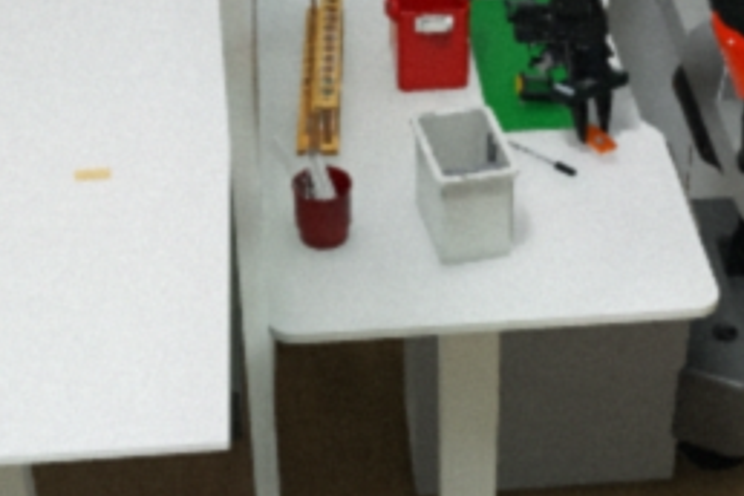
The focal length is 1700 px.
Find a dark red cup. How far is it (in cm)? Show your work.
Position in the image: (330, 232)
Edges: (294, 207), (351, 207)
Size in pixels = 351 - 294 = 57 px
Physical size ≈ 7.5 cm
Depth = focal length * physical size / size in pixels = 1700 * 7.5 / 57 = 223.7 cm
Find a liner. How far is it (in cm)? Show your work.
Position in the image: (468, 223)
Edges: (461, 107), (472, 262)
Size in pixels = sqrt((472 - 461)^2 + (262 - 107)^2) = 155 px
Physical size ≈ 21.3 cm
Depth = focal length * physical size / size in pixels = 1700 * 21.3 / 155 = 233.6 cm
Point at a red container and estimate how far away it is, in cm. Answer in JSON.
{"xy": [425, 59], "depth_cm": 256.9}
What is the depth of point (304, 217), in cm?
225.6
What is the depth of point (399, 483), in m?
2.965
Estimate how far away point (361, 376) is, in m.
3.189
